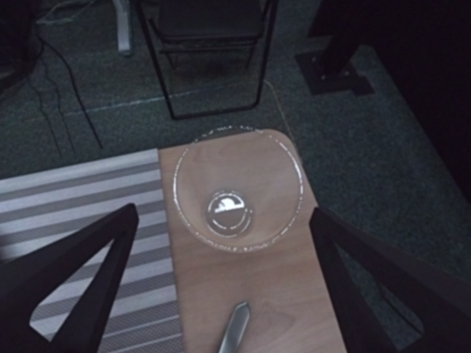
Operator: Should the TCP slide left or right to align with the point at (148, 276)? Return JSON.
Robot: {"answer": "left"}
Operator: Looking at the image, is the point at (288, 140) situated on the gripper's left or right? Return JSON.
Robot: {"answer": "right"}
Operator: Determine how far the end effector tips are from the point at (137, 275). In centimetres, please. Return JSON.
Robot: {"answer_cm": 12.2}
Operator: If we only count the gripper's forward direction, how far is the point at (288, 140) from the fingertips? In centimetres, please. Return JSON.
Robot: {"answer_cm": 13.2}
